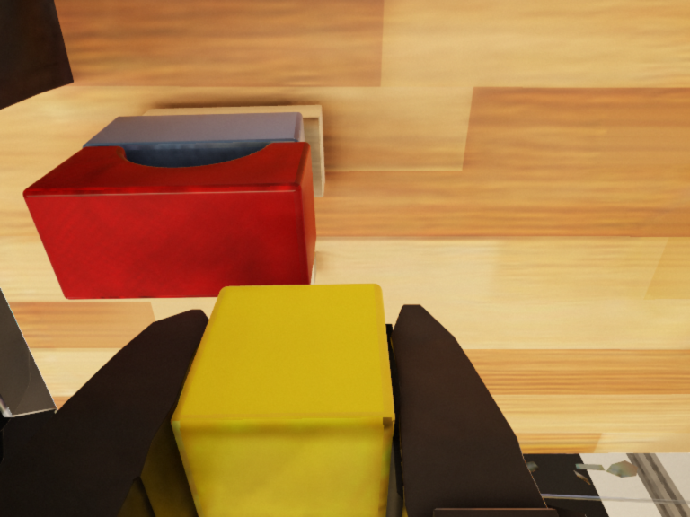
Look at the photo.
how far behind the red arch block seen at (179, 250), depth-wise, is point (644, 39)? I need it in cm. A rough figure will do.
Answer:
5 cm
So how far away from us is point (575, 11) in this picture? I need it in cm. A rough figure will do.
Answer:
15 cm
Looking at this photo, is point (293, 486) farther from the camera than point (123, 305)? (Y/N)
Answer:
N
Given point (473, 219) and point (252, 319), return the one farther from the camera.
Answer:
point (473, 219)
If I drew a straight line from the red arch block seen at (179, 250) to point (293, 486), how long would it be? I need it in cm. A rough figure will do.
Answer:
6 cm
Give me the range from the camera to point (669, 62). I need it in cm. A rough figure will do.
Answer:
16 cm
